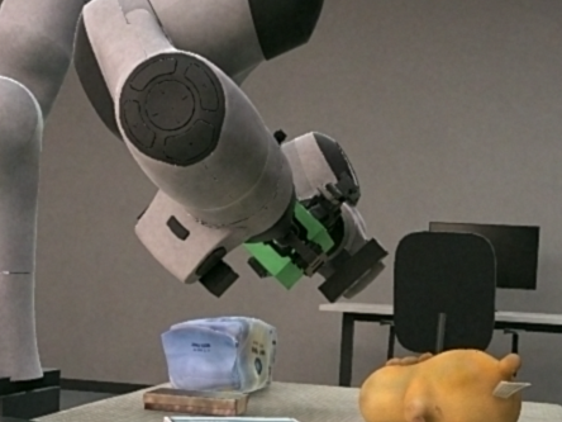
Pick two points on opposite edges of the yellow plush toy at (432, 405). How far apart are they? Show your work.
Physical size ≈ 17.4 cm
Opposite edges: (359, 405), (521, 405)
Apparent size = 521 − 359 = 162 px
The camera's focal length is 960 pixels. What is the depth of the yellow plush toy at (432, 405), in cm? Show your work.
Distance from the camera = focal length × physical size ÷ apparent size = 960 × 17.4 ÷ 162 = 103.1 cm
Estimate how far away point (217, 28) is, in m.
0.652
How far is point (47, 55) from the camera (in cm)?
125.7
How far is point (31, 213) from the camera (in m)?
1.269
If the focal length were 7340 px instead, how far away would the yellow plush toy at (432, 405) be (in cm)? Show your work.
Distance from the camera = focal length × physical size ÷ apparent size = 7340 × 17.4 ÷ 162 = 788.4 cm
